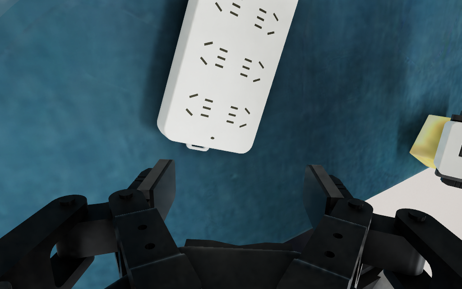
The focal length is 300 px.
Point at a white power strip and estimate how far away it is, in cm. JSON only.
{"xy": [222, 109], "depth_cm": 26.1}
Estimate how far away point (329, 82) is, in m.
0.35
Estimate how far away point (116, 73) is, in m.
0.24
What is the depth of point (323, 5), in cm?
31.8
